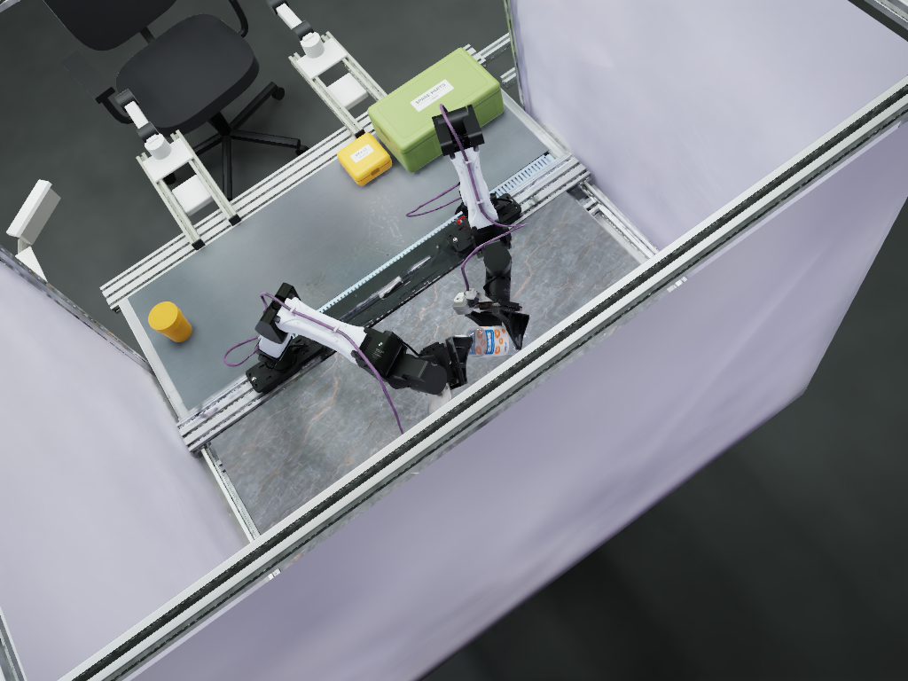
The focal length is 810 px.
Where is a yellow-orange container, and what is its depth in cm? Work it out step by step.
Position in the image: (362, 150)
Endpoints: (346, 171), (382, 147)
Apparent size = sqrt((382 - 346)^2 + (171 - 147)^2) = 43 px
Actual size ≈ 11.7 cm
Distance from the camera = focal length * actual size / apparent size = 810 * 11.7 / 43 = 220.4 cm
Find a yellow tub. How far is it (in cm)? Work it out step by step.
Position in the image: (168, 316)
Endpoints: (154, 307), (186, 339)
Apparent size = sqrt((186 - 154)^2 + (339 - 307)^2) = 45 px
Actual size ≈ 11.7 cm
Distance from the camera = focal length * actual size / apparent size = 810 * 11.7 / 45 = 210.6 cm
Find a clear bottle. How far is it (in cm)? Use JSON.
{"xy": [494, 339], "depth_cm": 173.0}
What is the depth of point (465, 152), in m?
1.679
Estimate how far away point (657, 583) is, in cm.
235.0
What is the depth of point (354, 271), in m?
2.101
